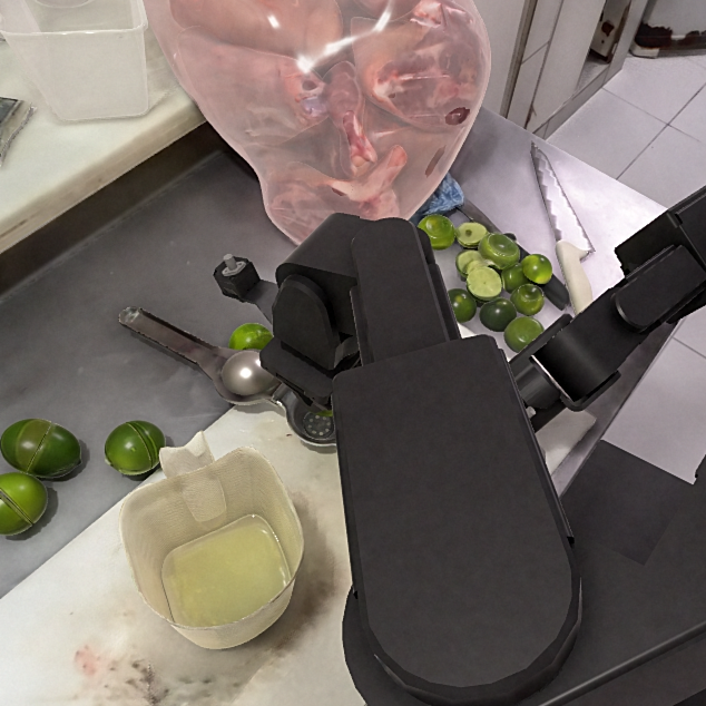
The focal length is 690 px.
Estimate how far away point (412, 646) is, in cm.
23.4
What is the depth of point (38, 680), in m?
0.55
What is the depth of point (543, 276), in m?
0.82
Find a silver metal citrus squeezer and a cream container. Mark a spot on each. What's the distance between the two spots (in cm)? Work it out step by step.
Silver metal citrus squeezer: at (242, 381), depth ≈ 66.5 cm
Cream container: at (198, 539), depth ≈ 60.7 cm
Offset in the image plane ≈ 14.5 cm
Depth offset = 66.5 − 60.7 = 5.8 cm
Distance = √(offset in the image plane² + depth offset²) = √(14.5² + 5.8²) = 15.6 cm
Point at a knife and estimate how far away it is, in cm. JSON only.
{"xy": [569, 249], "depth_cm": 86.2}
